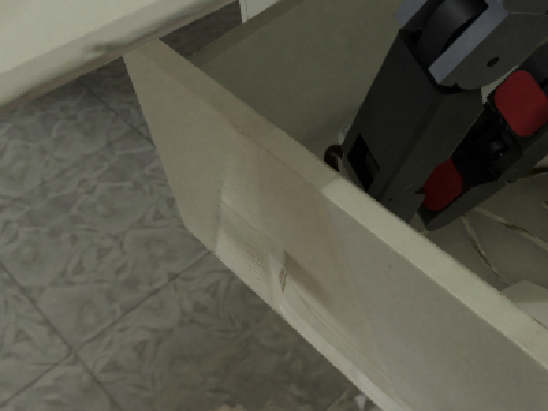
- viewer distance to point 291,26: 19.2in.
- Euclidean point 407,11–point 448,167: 5.7in.
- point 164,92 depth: 17.3in.
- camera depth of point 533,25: 11.1in.
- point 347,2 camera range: 20.2in.
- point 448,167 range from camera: 16.7in.
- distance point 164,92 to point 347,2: 6.4in.
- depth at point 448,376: 14.3in.
